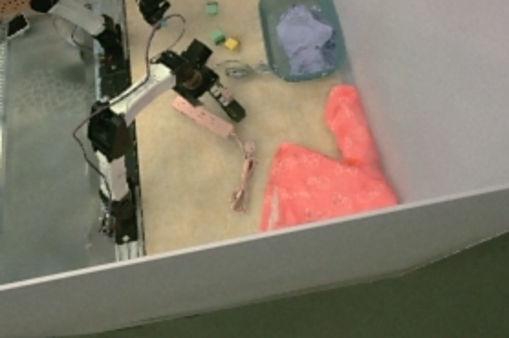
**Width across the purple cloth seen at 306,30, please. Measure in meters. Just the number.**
0.18

